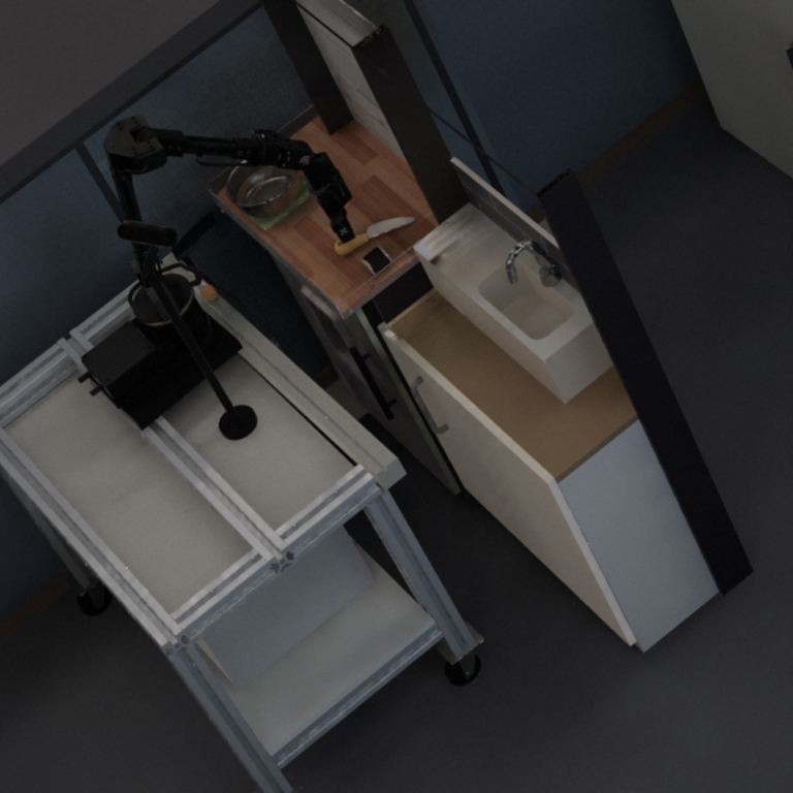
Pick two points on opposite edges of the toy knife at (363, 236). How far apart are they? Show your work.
True size ~ 11.9 cm
Edge pixels: (335, 250), (405, 216)
Size in the image = sqrt((405 - 335)**2 + (250 - 216)**2) = 78 px
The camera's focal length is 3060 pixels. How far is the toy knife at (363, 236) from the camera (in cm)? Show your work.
Distance from the camera = focal length * true size / size in the image = 3060 * 11.9 / 78 = 466.8 cm
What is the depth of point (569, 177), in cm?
402.0
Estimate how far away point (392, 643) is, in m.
4.59
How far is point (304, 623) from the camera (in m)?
4.64
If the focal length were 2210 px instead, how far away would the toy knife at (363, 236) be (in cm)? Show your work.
Distance from the camera = focal length * true size / size in the image = 2210 * 11.9 / 78 = 337.2 cm
